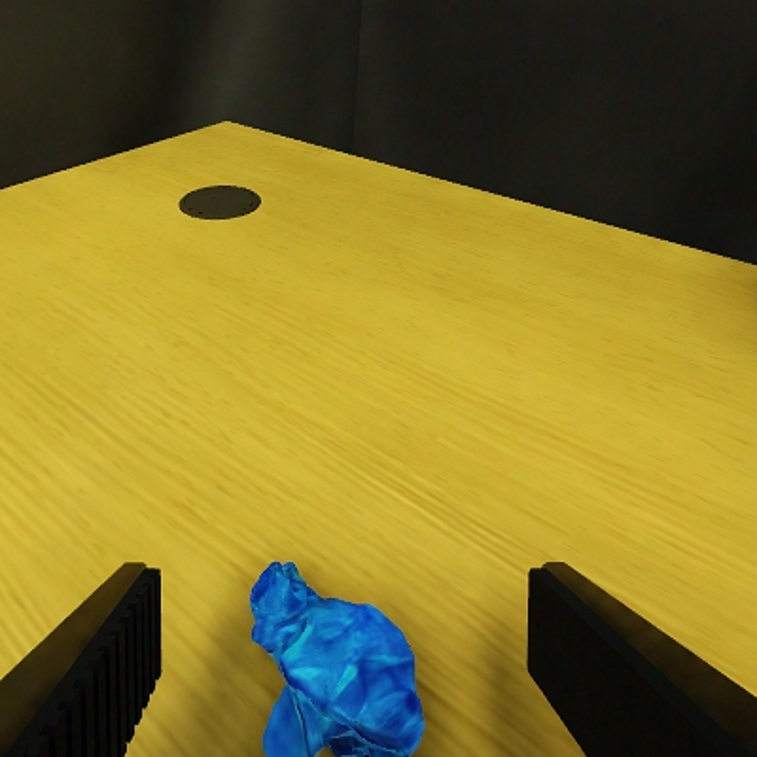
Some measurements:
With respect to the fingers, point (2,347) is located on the left.
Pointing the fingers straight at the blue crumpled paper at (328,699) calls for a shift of 0.002 m to the left and 0.032 m down.
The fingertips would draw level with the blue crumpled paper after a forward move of 0.017 m.
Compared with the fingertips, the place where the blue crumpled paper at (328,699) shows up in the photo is lower.
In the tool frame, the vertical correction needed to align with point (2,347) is 0.053 m up.
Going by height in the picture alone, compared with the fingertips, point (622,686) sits lower.
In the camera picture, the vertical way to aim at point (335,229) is up.
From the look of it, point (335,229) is 0.376 m from the camera.
